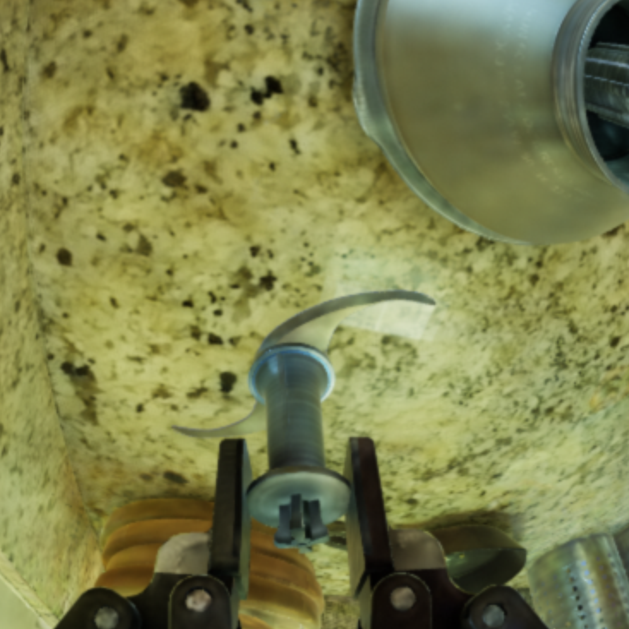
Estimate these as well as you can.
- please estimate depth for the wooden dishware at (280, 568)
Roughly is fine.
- 11 inches
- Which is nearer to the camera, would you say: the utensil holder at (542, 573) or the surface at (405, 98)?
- The surface at (405, 98)
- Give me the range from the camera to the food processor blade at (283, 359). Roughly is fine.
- 5 inches
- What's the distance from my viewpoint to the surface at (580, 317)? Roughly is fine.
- 8 inches
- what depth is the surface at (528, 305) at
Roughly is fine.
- 8 inches
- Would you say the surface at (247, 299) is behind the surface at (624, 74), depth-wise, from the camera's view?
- Yes
